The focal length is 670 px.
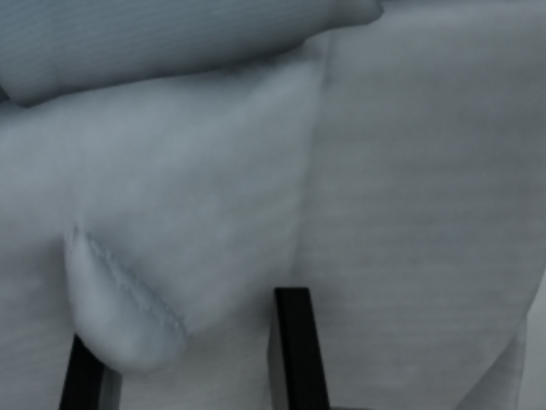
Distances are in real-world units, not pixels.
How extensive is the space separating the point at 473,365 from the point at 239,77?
8.5 cm

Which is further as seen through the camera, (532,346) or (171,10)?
(532,346)

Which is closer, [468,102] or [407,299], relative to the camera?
[468,102]

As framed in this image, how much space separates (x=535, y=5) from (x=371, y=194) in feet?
0.134

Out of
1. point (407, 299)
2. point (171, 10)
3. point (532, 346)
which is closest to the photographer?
point (171, 10)

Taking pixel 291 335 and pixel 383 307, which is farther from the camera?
pixel 383 307

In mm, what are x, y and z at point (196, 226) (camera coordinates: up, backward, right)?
(-4, -123, -14)

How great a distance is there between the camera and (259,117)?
0.117 m

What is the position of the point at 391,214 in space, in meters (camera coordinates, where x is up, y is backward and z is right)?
(-0.002, -0.129, 0.022)

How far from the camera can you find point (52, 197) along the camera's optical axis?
11.2 cm

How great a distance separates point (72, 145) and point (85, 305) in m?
0.027

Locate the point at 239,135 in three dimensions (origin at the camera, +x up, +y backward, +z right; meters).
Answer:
(0.012, -0.118, -0.006)

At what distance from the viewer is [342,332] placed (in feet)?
0.488

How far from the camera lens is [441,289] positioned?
0.138m

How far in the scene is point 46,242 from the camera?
4.53 inches

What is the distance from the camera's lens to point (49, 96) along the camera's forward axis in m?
0.113

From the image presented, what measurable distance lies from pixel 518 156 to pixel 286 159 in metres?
0.039

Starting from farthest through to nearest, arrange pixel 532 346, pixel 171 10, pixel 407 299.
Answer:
pixel 532 346 > pixel 407 299 > pixel 171 10

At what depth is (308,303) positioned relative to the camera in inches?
5.04

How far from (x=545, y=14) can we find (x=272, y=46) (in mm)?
42

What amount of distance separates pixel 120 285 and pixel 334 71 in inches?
2.05

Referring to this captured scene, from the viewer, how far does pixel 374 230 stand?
0.432 feet

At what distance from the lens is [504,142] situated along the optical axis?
4.60 inches
